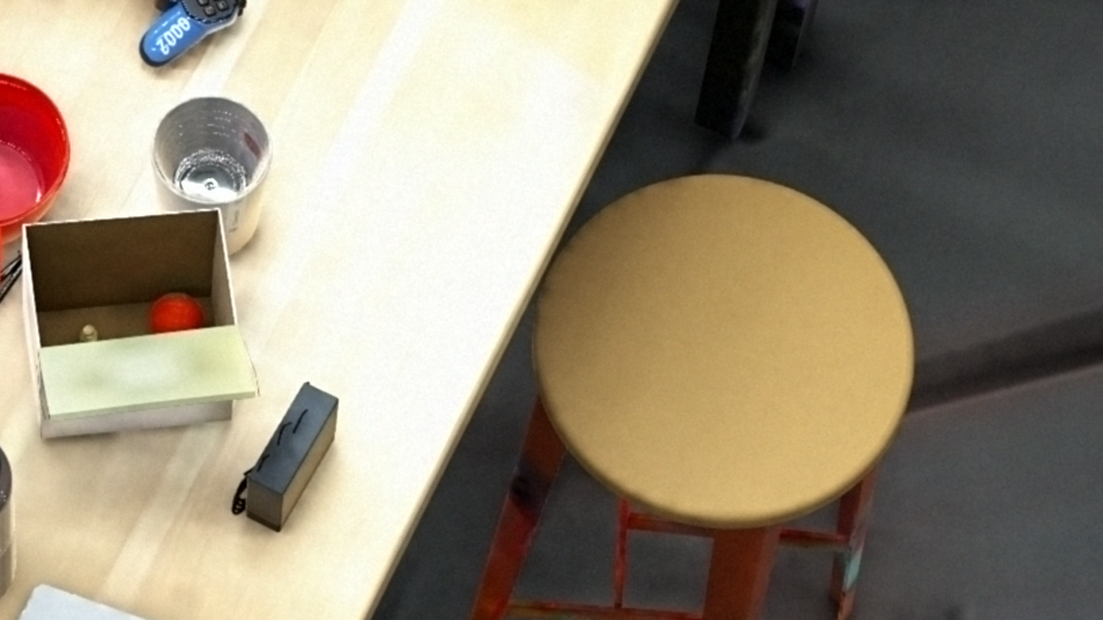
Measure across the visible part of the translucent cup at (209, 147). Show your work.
Actual size ≈ 9.4 cm
Edges: (152, 147), (271, 147)
Apparent size = 271 − 152 = 119 px
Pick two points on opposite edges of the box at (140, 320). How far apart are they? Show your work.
Actual size ≈ 16.6 cm
Edges: (25, 332), (234, 312)
Apparent size = √((234 − 25)² + (332 − 312)²) = 210 px
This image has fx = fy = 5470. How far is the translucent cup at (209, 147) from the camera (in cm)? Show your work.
Distance = focal length × actual size / apparent size = 5470 × 9.4 / 119 = 432.1 cm
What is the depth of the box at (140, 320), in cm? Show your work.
Distance = focal length × actual size / apparent size = 5470 × 16.6 / 210 = 432.4 cm
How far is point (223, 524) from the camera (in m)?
4.358
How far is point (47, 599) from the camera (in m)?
4.298
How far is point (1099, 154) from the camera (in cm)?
563.8
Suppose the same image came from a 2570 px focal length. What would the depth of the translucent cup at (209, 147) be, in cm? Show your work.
Distance = focal length × actual size / apparent size = 2570 × 9.4 / 119 = 203.0 cm
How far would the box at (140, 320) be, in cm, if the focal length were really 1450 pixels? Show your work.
Distance = focal length × actual size / apparent size = 1450 × 16.6 / 210 = 114.6 cm
